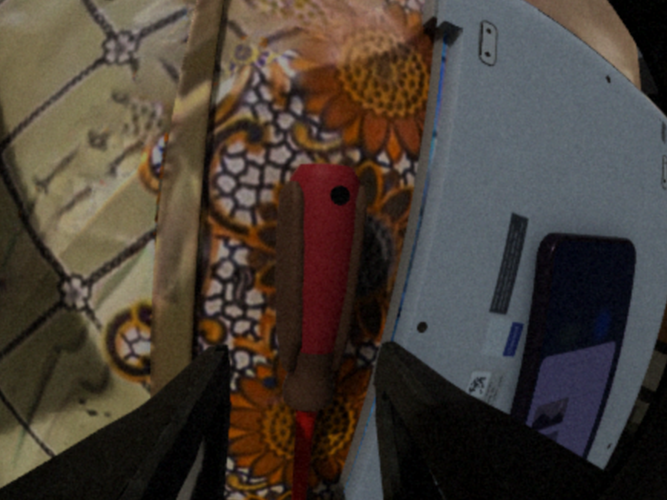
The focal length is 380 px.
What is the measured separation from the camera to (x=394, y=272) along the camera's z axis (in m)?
0.151

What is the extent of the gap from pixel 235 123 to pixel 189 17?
0.049 m

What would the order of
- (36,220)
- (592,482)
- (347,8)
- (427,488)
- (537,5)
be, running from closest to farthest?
1. (592,482)
2. (427,488)
3. (36,220)
4. (347,8)
5. (537,5)

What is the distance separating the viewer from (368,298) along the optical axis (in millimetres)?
150

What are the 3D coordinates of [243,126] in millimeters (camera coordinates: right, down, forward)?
(-32, -46, 130)

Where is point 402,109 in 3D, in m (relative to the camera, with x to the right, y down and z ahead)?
(0.029, -0.057, 0.145)

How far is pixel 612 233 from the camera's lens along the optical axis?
16.2cm

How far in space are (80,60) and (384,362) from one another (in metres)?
0.152

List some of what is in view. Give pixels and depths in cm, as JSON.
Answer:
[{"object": "red screwdriver", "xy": [319, 203], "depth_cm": 11.3}, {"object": "smartphone", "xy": [580, 302], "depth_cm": 14.6}, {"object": "long flat strip", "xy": [174, 299], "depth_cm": 12.7}]

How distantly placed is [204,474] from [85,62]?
0.487ft

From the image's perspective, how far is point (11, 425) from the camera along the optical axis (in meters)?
0.114

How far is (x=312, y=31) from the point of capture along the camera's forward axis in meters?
0.133

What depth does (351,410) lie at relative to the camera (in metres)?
0.154

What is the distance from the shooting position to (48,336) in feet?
0.386

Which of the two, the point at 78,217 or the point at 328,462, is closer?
the point at 78,217

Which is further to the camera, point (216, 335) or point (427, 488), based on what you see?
point (216, 335)

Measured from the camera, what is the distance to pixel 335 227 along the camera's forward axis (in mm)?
114

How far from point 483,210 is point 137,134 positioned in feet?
0.436
